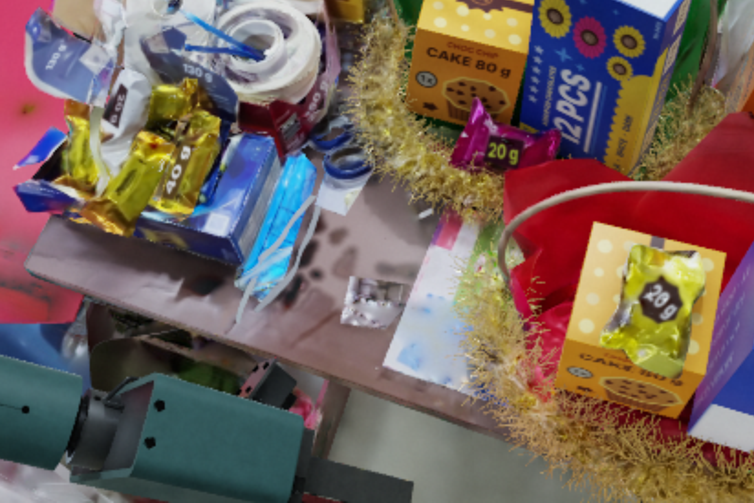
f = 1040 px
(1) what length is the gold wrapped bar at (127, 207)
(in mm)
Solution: Approximately 84 mm.
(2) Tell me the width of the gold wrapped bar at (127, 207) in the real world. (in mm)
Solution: Approximately 38 mm.
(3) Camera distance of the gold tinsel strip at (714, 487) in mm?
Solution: Approximately 667 mm.
